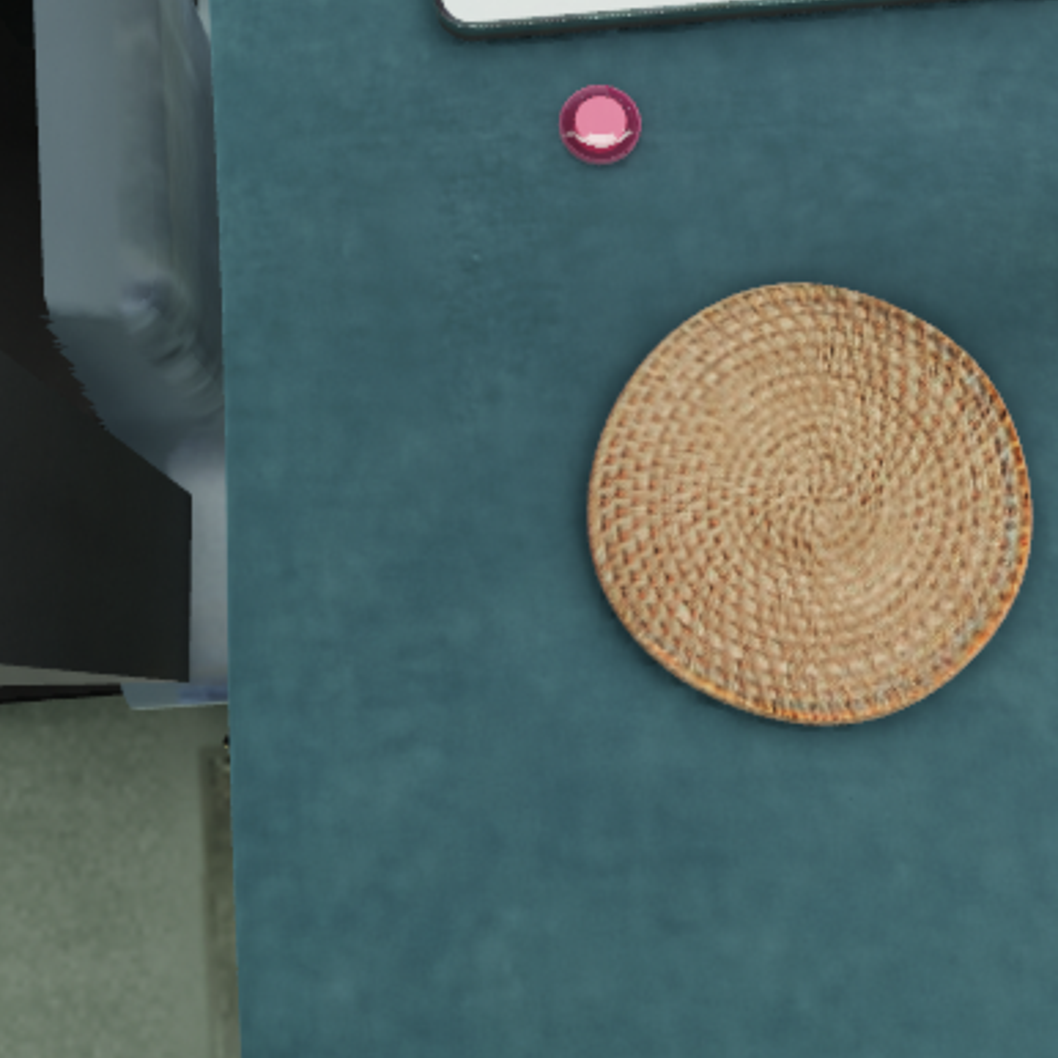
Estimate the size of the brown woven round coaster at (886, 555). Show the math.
Actual size ≈ 15.5 cm
Opposite edges: (613, 407), (1011, 605)
Size in pixels = √((1011 - 613)² + (605 - 407)²) = 445 px
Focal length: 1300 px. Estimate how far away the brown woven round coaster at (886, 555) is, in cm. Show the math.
Depth = focal length · actual size / size in pixels = 1300 · 15.5 / 445 = 45.3 cm
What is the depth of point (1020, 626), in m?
0.46
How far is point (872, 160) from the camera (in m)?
0.48
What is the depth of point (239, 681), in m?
0.46
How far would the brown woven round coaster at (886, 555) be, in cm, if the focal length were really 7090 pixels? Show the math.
Depth = focal length · actual size / size in pixels = 7090 · 15.5 / 445 = 247.0 cm
